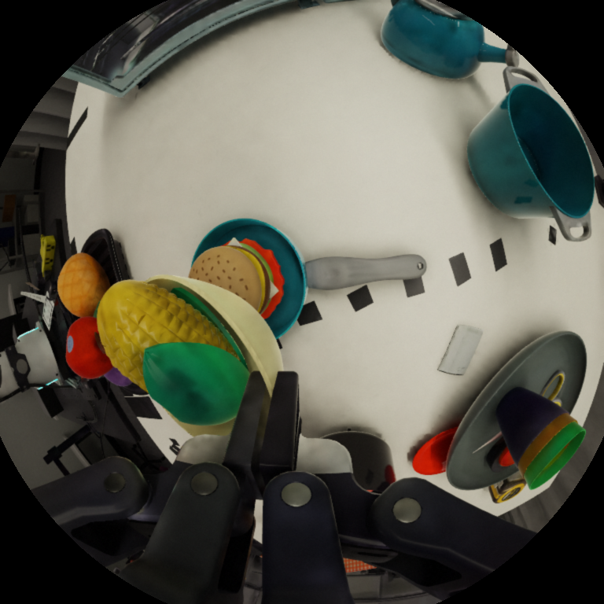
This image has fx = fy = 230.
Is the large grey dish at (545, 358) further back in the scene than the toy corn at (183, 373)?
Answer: yes
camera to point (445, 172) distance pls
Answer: 15.5 cm
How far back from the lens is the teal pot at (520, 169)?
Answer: 8.4 cm
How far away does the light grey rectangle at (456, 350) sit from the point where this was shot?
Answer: 18.8 cm
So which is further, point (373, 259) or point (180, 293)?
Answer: point (373, 259)
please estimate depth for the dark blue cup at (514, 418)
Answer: 13.7 cm
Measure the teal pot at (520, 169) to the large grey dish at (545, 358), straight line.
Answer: 22.7 cm
